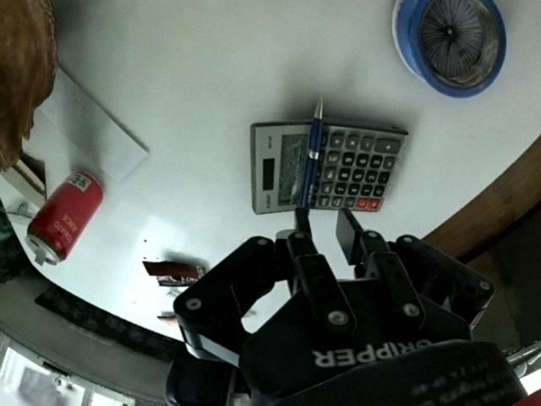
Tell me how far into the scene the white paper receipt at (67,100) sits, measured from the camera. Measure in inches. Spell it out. eight inches
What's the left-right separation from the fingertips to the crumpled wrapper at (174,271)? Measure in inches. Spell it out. left eight inches
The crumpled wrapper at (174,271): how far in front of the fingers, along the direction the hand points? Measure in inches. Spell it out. seven inches
